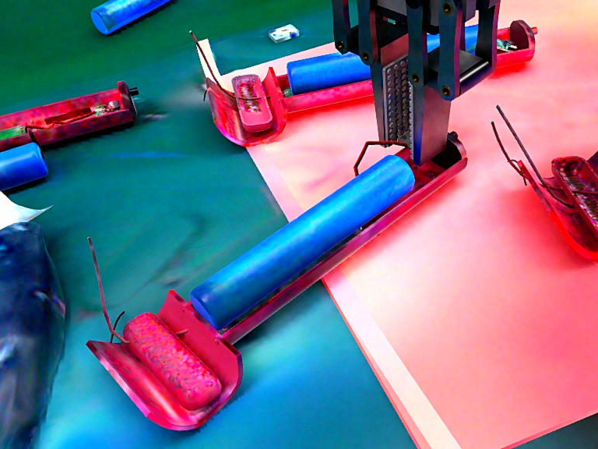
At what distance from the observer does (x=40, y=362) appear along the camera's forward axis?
0.349m

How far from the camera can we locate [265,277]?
0.341 metres

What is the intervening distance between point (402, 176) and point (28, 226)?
8.81 inches

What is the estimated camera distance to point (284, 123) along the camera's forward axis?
465mm

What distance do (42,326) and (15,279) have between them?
0.034 meters

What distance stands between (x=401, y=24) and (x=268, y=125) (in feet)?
0.408

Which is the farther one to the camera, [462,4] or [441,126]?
[441,126]

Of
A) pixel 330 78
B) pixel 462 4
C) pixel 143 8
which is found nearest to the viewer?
pixel 462 4

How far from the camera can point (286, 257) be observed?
0.347 meters

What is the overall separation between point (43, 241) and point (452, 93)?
25.1 centimetres

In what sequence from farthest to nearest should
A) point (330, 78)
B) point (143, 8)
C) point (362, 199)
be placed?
point (143, 8)
point (330, 78)
point (362, 199)

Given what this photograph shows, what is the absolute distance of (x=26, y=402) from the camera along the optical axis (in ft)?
1.100

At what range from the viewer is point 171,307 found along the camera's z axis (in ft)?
1.175

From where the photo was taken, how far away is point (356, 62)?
0.471 meters

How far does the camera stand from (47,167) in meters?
0.481

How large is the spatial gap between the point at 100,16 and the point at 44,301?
13.17 inches

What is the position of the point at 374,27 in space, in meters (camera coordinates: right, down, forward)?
(0.040, -0.103, 0.358)

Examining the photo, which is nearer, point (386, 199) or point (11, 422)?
point (11, 422)

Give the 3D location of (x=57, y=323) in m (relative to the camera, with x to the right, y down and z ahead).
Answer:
(-0.131, 0.054, 0.369)

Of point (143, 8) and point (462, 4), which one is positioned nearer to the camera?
point (462, 4)

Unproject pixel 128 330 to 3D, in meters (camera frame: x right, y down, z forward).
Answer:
(-0.087, 0.054, 0.348)

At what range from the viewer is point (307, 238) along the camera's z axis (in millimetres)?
353

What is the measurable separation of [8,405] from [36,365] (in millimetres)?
23
